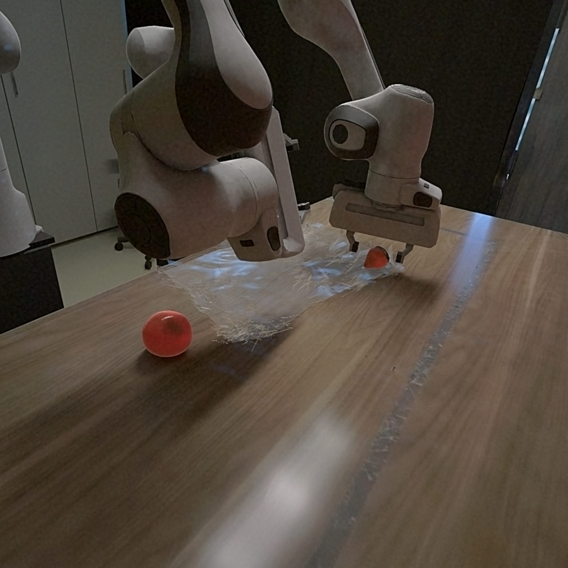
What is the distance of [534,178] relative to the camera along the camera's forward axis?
6.735 ft

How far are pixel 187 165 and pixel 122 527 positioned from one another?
12.93 inches

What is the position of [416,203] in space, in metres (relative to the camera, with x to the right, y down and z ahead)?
(0.225, -0.136, 0.683)

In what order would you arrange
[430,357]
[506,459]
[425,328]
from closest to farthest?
[506,459], [430,357], [425,328]

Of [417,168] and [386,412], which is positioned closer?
[386,412]

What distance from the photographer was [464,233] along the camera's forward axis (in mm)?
1009

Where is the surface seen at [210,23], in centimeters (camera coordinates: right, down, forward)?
(-6.1, -21.5, 33.3)

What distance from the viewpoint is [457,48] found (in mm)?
2007

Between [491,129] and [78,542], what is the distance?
233.4 cm

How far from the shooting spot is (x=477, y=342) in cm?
59.8

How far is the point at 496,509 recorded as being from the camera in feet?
1.21

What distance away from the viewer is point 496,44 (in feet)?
6.26

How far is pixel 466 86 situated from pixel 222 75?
2138 mm

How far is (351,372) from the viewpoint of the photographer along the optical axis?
1.701 ft

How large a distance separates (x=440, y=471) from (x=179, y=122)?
1.345 feet

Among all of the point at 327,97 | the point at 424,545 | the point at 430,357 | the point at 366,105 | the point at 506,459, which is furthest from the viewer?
the point at 327,97

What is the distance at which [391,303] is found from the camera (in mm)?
680

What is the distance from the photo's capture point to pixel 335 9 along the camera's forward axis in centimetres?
65.5

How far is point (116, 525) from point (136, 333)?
0.27 m

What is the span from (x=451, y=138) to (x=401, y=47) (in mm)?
546

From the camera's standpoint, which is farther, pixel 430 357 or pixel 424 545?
pixel 430 357

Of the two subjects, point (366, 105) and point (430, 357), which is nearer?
point (430, 357)

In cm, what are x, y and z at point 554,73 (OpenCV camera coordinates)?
(124.7, -96.7, 186.1)
